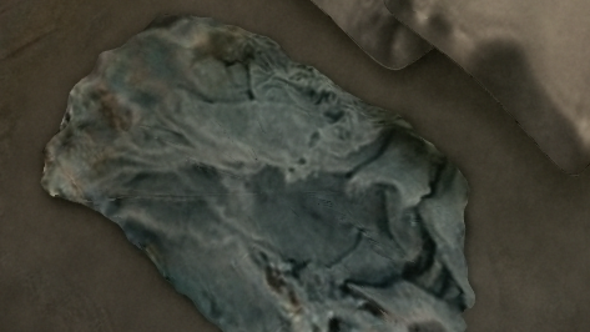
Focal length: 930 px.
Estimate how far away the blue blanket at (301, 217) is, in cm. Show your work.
Actual span ≈ 66.7 cm
Edges: (76, 83), (462, 313)
Span in the image = √((462 - 76)² + (313 - 83)²) = 449 px
Depth = focal length · actual span / span in the image = 930 · 66.7 / 449 = 138.2 cm
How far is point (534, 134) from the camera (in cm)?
125.2
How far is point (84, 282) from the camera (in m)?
1.347
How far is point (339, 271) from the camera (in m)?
1.293
